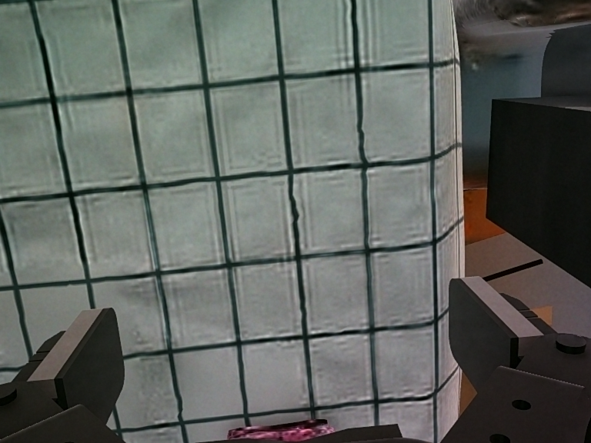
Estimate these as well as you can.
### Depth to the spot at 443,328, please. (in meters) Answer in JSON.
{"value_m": 0.330}

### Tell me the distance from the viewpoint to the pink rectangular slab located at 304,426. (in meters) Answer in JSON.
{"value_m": 0.329}

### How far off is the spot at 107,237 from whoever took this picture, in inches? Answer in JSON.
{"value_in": 11.8}

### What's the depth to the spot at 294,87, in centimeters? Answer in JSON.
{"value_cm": 28.4}

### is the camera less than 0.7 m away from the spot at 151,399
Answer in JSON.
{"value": true}

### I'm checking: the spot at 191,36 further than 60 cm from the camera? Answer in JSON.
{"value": false}

